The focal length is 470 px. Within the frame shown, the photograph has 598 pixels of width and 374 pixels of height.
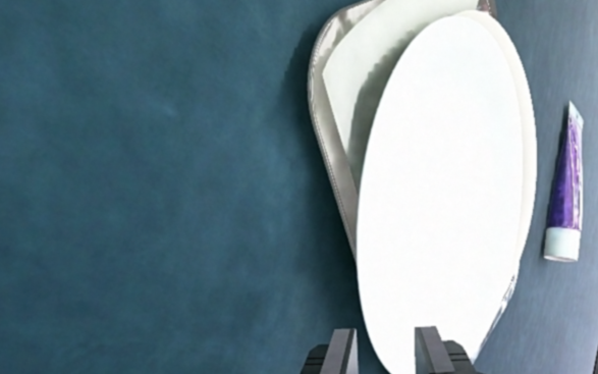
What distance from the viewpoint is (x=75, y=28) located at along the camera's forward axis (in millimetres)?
143

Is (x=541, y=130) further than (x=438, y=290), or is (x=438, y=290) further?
(x=541, y=130)

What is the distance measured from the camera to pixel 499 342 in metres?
0.399

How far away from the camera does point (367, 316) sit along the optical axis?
198 mm

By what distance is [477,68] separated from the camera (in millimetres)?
271

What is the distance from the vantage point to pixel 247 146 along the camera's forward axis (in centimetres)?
18.6

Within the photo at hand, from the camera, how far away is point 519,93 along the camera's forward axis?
0.321 m

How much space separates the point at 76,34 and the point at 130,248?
0.063 meters

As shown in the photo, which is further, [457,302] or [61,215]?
[457,302]

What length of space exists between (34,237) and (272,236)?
0.278 ft

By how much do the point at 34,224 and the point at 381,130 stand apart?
0.408 feet

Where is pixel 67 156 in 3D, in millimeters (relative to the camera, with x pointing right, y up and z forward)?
(-63, 8, 143)

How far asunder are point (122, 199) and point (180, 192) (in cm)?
1.9

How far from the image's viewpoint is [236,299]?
18.7 centimetres

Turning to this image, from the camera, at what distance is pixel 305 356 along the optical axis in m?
0.217

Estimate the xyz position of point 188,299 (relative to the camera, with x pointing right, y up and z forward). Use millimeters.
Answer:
(-38, -40, 172)

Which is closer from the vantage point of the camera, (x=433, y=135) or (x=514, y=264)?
(x=433, y=135)
